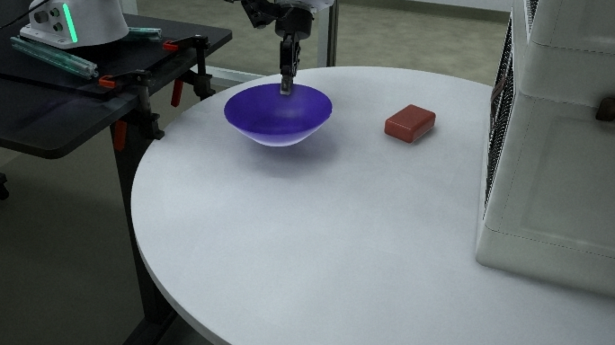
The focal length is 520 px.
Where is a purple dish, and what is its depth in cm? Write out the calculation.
Position in the image: (287, 119)
Opposite edges: (224, 114), (330, 114)
Apparent size = 330 - 224 = 106 px
Actual size ≈ 19.4 cm
Depth = focal length × actual size / apparent size = 520 × 19.4 / 106 = 95.2 cm
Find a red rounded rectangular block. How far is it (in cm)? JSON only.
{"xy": [405, 126], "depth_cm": 100.7}
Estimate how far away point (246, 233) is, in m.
0.784
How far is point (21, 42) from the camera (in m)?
1.106
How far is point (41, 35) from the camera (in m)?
1.072
